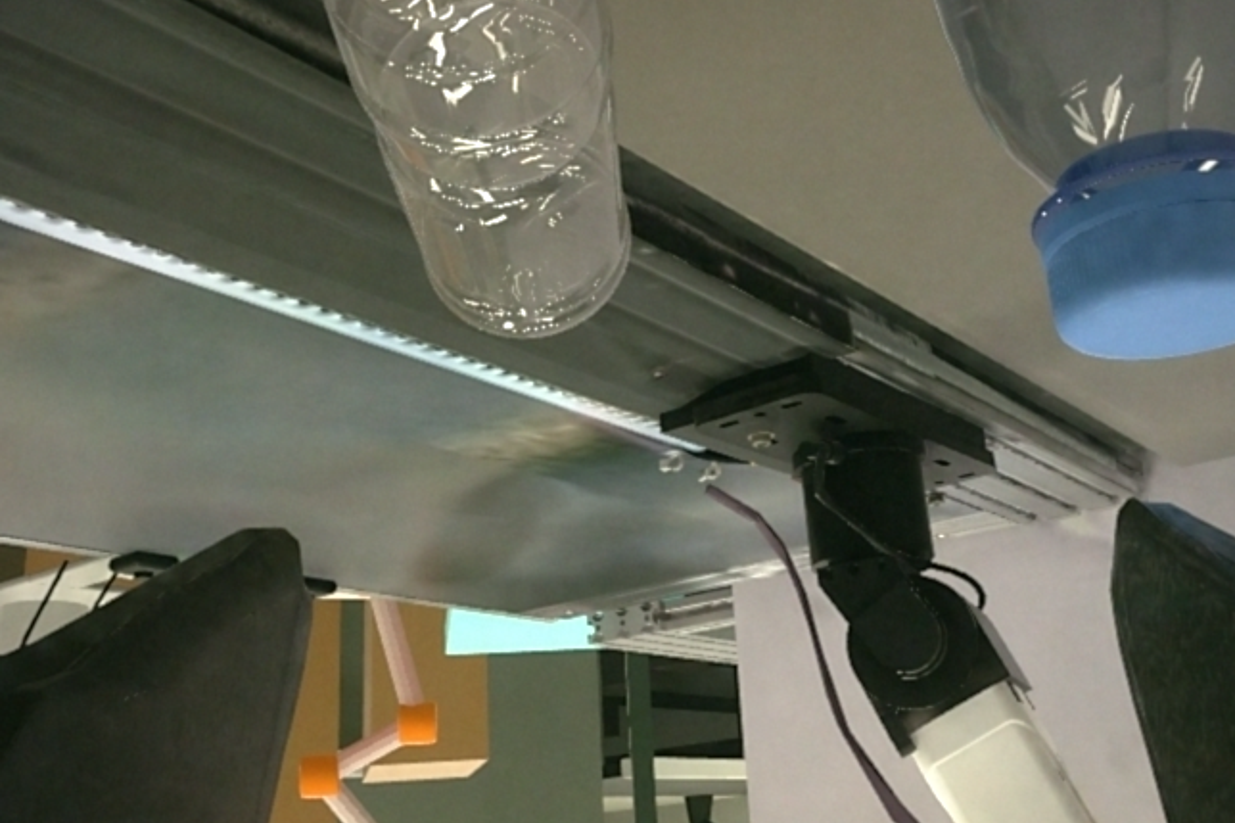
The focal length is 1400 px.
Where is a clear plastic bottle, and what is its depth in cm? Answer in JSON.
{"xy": [526, 190], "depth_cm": 34.5}
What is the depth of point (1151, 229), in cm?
16.4
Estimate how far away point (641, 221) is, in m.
0.517
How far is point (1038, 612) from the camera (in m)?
0.988
